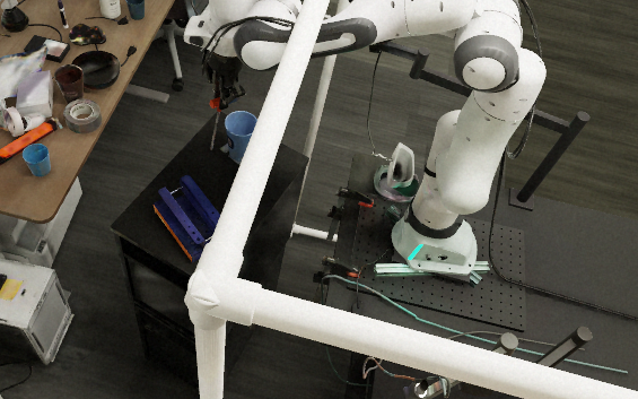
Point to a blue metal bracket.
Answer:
[197,226]

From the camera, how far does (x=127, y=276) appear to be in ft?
5.829

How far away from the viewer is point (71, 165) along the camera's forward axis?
6.384 feet

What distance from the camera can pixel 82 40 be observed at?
223.5 cm

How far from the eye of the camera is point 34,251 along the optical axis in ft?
7.632

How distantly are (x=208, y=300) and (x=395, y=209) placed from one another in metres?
1.167

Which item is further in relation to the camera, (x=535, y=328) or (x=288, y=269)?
(x=288, y=269)

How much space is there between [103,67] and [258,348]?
48.39 inches

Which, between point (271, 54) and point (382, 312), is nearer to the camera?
point (271, 54)

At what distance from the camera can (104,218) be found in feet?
8.760

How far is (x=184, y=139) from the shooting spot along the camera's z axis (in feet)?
9.783

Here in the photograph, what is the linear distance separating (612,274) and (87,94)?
175.5 centimetres

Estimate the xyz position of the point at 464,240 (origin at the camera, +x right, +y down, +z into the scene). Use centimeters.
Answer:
(36.0, 10.1, 154.9)

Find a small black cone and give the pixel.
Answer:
(10, 24)

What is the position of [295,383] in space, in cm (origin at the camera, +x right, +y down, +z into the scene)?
(-9.3, 71.4, 239.8)

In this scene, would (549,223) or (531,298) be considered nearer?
(531,298)

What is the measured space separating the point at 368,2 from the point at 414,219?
60.8 cm

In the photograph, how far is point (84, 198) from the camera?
8.895ft

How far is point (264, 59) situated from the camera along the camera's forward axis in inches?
42.96
